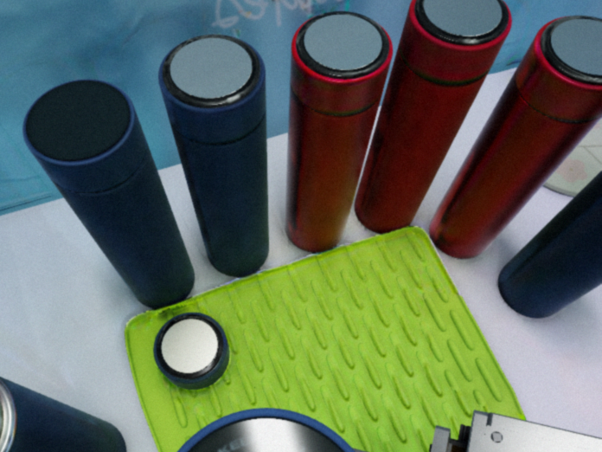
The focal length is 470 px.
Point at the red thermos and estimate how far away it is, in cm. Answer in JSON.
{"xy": [400, 179], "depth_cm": 39.7}
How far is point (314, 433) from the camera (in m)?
0.130
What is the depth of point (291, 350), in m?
0.427
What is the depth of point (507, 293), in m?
0.441
